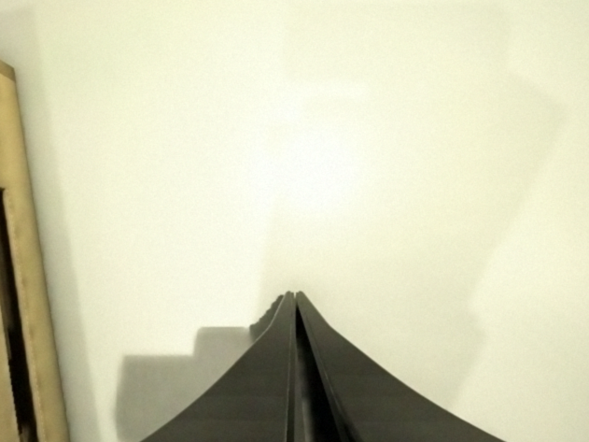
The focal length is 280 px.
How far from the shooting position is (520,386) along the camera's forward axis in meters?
0.134

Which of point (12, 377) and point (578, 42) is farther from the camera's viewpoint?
point (578, 42)

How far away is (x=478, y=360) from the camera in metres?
0.134

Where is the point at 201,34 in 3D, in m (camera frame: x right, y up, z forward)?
(-0.046, 0.092, 0.137)

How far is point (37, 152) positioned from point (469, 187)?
8.18 inches

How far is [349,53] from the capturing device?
140 millimetres

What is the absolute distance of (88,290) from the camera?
128 mm

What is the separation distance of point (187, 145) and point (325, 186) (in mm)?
69

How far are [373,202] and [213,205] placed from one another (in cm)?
7.7

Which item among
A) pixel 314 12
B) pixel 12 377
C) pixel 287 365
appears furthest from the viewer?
pixel 314 12

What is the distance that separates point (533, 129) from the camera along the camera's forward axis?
14.1 centimetres

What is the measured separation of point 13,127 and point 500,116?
9.07 inches

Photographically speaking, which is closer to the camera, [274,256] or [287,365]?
[287,365]

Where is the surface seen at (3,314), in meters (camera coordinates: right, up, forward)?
(-0.133, -0.043, 0.123)

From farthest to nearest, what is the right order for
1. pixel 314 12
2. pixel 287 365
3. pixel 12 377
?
pixel 314 12
pixel 12 377
pixel 287 365

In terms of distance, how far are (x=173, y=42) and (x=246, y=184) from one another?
7.9 centimetres

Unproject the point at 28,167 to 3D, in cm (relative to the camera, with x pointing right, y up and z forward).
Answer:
(-12.7, 2.5, 12.9)

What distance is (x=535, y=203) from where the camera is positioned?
5.49 inches

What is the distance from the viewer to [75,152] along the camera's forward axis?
0.131m

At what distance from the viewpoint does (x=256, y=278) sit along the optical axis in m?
0.131

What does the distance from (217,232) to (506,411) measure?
0.157 metres

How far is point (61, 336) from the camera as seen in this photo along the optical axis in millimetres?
126
